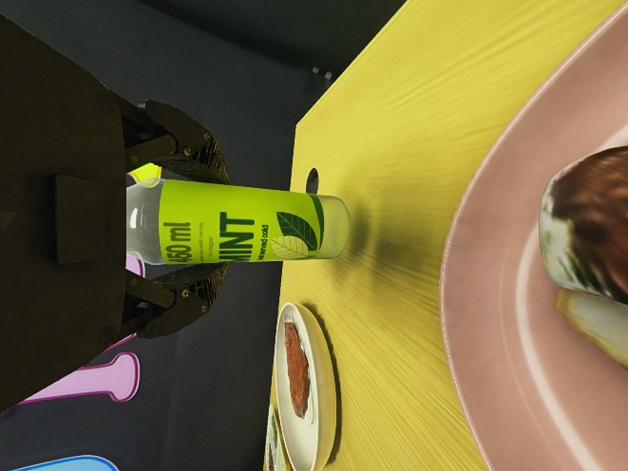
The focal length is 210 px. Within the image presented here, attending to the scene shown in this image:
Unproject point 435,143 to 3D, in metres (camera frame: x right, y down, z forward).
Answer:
(0.084, -0.064, 0.153)

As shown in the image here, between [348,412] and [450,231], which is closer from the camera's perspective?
[450,231]

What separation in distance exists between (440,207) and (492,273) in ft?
0.179

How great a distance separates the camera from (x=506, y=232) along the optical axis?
10.3 cm

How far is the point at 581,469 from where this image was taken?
0.267ft

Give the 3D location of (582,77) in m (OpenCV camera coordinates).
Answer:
(0.088, -0.052, 0.074)

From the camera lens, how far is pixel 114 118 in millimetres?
60

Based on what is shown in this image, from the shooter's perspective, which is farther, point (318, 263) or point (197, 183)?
point (318, 263)

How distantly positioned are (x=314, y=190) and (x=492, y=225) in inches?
12.77

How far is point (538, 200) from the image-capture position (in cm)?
9.6

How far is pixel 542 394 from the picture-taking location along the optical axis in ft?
0.303

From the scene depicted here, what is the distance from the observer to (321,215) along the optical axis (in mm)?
178

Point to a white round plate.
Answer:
(312, 456)

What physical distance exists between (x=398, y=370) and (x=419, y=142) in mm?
178

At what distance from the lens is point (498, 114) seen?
0.389 ft

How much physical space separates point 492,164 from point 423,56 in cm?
13.2

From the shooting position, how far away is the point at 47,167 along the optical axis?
1.80 inches

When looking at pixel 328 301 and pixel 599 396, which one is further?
pixel 328 301
